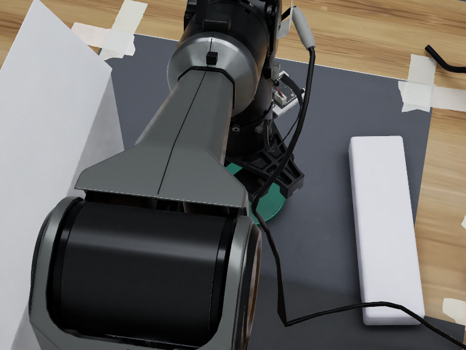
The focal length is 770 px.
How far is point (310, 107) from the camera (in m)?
0.868
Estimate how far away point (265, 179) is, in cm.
66.8
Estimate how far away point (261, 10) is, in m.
0.521
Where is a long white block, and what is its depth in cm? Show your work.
Position in the image: (388, 197)
Opposite edges: (355, 231), (413, 224)
Size in pixels = sqrt((413 - 355)^2 + (231 - 224)^2) = 58 px
Actual size ≈ 5.7 cm
Depth = focal length * actual size / size in pixels = 770 * 5.7 / 58 = 75.7 cm
